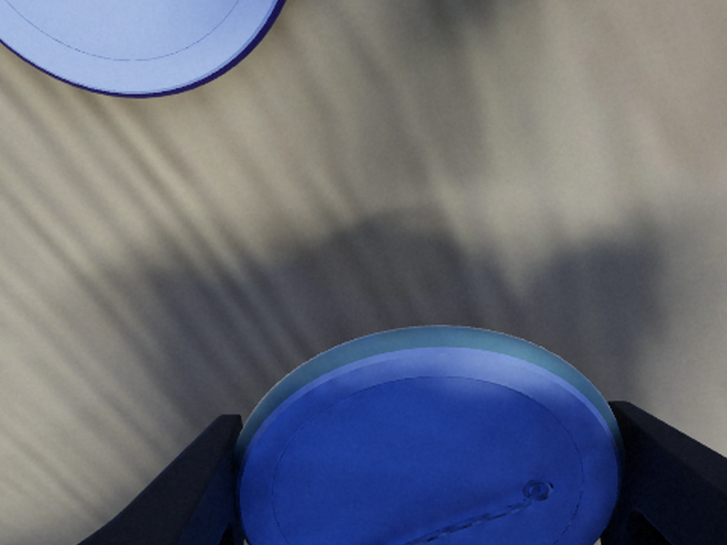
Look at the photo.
Now determine: point (47,59) or point (484,352), which is farther from the camera?
Point (47,59)

Less than 20 centimetres between the lens and the blue brooch at (463,433)? True or false?
True

Give me the range from the camera to point (365,488).
9.6 centimetres

